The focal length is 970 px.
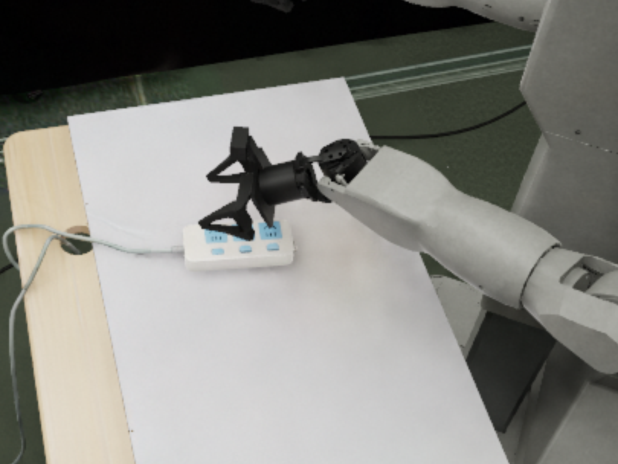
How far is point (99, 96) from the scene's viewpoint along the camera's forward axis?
261.5cm

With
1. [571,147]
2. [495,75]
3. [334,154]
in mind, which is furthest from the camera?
[495,75]

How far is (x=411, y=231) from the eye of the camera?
1.250m

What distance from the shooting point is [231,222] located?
154.8 centimetres

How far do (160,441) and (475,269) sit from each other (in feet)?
1.582

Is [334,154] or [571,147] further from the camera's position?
[334,154]

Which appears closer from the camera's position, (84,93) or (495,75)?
(84,93)

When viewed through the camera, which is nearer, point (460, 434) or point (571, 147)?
point (571, 147)

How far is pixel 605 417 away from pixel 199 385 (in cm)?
72.6

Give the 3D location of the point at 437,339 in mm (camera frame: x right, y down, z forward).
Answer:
(190, 160, 1450)

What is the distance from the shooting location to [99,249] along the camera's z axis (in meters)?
1.492

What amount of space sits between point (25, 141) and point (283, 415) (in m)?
0.678

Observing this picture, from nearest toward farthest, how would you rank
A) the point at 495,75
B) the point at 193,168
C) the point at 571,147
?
the point at 571,147
the point at 193,168
the point at 495,75

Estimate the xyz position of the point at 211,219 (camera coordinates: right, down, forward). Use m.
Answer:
(-0.139, -0.018, 1.372)

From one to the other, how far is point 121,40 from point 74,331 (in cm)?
130.1

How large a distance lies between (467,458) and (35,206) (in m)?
0.782

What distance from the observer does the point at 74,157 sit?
1.636 meters

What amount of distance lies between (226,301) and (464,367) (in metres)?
0.365

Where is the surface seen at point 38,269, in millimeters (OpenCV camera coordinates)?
(-418, 58, 1492)

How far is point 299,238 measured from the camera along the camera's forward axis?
5.054ft

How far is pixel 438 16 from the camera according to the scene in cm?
283.7

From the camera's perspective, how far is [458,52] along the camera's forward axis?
9.385 ft

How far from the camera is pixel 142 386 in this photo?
53.37 inches
